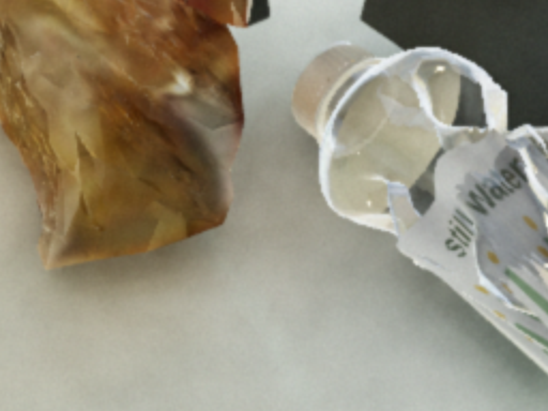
whats closer to the camera the point at 230,131 or the crumpled snack bag at 52,26
Format: JSON
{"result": "point at 230,131"}
whats closer to the camera the point at 390,264 or the point at 245,1
Format: JSON
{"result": "point at 245,1"}
whats closer to the camera the point at 452,362 or the point at 296,48
Format: JSON
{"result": "point at 452,362"}
